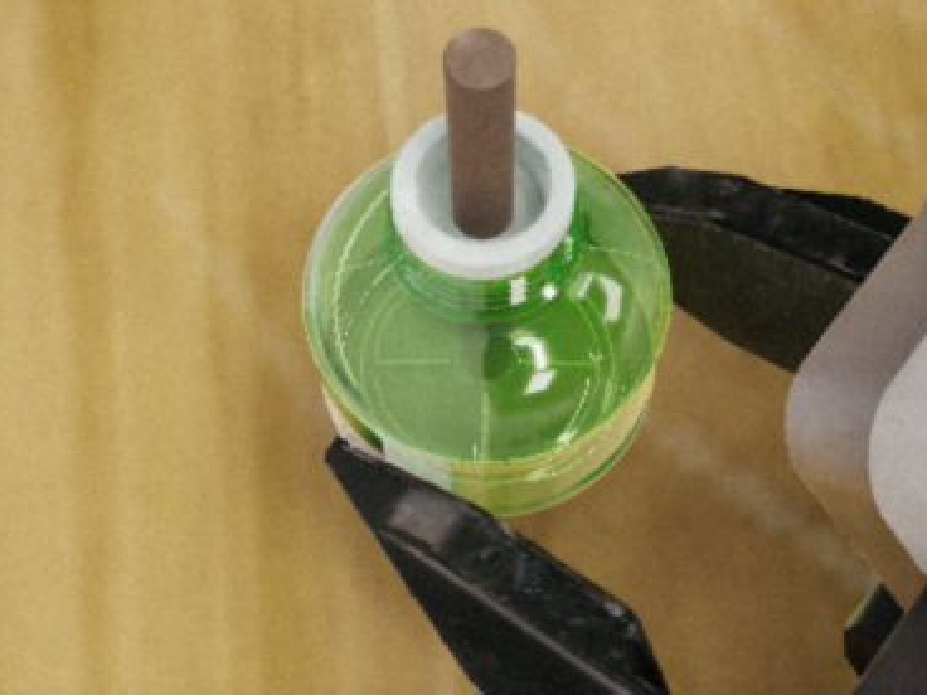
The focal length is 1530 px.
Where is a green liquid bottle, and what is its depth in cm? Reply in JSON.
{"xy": [421, 285], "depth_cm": 17.1}
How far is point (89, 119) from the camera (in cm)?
26.7
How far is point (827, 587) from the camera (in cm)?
22.1
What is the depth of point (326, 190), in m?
0.26
